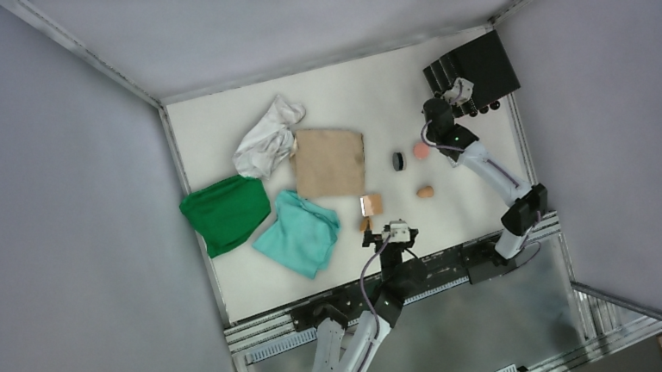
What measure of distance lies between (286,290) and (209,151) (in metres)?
0.504

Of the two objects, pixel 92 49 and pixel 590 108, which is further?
pixel 590 108

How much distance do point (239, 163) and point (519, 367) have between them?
1220 mm

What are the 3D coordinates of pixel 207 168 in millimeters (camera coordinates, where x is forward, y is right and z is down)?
(1092, -381, -54)

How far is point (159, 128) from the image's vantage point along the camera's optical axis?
106.1 cm

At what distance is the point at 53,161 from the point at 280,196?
65.7 centimetres

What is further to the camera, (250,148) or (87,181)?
(250,148)

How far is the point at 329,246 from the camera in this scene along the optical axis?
3.727ft

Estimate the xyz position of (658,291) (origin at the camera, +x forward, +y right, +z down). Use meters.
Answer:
(1.031, 0.951, 0.307)

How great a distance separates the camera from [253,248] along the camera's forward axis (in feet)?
3.673

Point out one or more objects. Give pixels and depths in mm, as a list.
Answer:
- brown folded cloth [325,165]: 1133 mm
- turquoise cloth [310,244]: 1119 mm
- white cloth [275,132]: 1103 mm
- green cloth [237,210]: 1089 mm

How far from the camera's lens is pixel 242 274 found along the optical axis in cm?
111.5

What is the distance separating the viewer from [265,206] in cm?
111.7

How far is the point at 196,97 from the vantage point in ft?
3.596

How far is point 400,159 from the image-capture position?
1.132 m

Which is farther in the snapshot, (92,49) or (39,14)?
(92,49)

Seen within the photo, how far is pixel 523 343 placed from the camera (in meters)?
1.285

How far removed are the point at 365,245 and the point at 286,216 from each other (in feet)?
0.890
